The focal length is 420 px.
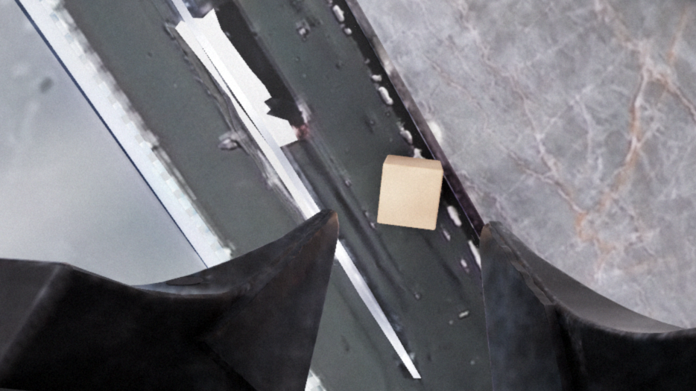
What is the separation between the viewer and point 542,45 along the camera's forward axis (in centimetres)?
17.8

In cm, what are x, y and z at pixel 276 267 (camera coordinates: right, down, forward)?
(-1.6, 1.6, 9.8)

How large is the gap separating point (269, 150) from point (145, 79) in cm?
6.6

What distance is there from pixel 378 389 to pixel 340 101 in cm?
15.7

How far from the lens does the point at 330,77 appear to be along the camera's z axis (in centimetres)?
19.9

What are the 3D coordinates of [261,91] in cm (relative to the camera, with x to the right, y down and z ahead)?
(-4.0, -5.0, 20.6)

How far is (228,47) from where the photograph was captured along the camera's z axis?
0.670ft

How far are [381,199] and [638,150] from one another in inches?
4.76

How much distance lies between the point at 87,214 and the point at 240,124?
3.85 inches

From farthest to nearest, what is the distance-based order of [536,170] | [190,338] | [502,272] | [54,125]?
[54,125] > [536,170] > [502,272] > [190,338]

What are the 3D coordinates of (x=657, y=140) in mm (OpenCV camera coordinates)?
(142, -25, 179)

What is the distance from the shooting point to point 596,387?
0.197 feet

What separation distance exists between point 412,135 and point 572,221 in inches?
3.48

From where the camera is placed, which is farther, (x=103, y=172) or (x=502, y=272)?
(x=103, y=172)

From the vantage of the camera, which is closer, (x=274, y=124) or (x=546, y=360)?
(x=546, y=360)

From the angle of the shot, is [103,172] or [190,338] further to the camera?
[103,172]

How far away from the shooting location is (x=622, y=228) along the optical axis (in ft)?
0.626

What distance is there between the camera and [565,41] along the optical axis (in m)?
0.176

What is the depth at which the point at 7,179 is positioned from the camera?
238mm

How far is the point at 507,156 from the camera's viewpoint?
19.2 centimetres

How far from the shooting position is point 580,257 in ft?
0.648

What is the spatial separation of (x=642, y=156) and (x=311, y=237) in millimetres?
162

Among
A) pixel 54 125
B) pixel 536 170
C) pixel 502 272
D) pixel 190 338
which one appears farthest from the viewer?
pixel 54 125
